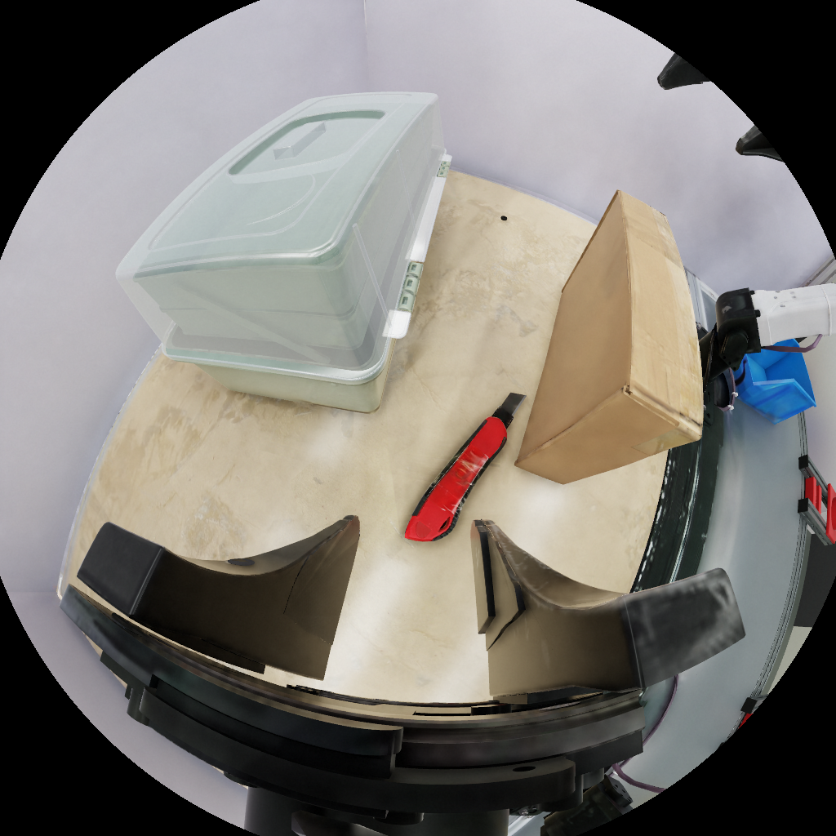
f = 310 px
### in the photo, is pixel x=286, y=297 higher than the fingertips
Yep.

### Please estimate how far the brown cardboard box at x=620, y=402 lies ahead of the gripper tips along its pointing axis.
Something like 0.039 m.

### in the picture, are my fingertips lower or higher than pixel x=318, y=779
The fingertips are higher in the picture.

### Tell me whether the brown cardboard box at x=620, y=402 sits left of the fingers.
nope

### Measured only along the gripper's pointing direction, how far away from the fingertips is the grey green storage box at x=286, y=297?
0.071 m or so.

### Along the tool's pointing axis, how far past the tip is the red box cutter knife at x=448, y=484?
0.101 m forward.

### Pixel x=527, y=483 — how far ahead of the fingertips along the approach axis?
0.117 m.

